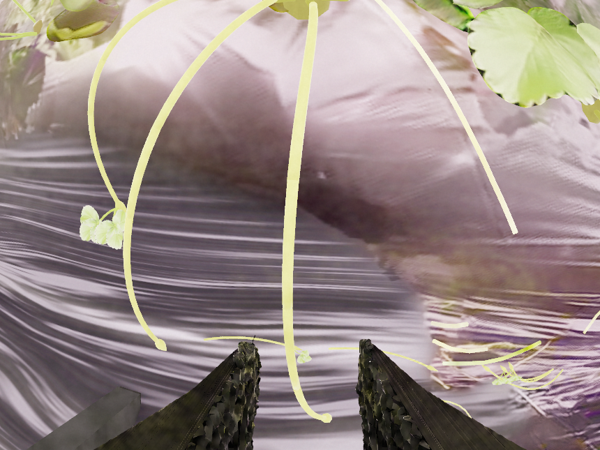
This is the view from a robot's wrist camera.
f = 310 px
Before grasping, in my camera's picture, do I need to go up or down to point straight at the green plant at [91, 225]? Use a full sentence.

In the wrist camera frame, the gripper points at the green plant at [91, 225] by going up.

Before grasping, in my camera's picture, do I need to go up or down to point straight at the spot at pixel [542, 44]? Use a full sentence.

In the wrist camera frame, the gripper points at the spot at pixel [542, 44] by going up.

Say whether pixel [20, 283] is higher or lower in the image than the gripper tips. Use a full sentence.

Pixel [20, 283] is higher in the image.

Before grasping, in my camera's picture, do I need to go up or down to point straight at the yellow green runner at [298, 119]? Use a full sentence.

In the wrist camera frame, the gripper points at the yellow green runner at [298, 119] by going up.

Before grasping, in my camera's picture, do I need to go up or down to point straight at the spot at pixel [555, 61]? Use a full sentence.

In the wrist camera frame, the gripper points at the spot at pixel [555, 61] by going up.

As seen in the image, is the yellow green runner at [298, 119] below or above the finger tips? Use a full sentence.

The yellow green runner at [298, 119] appears above the finger tips in the image.

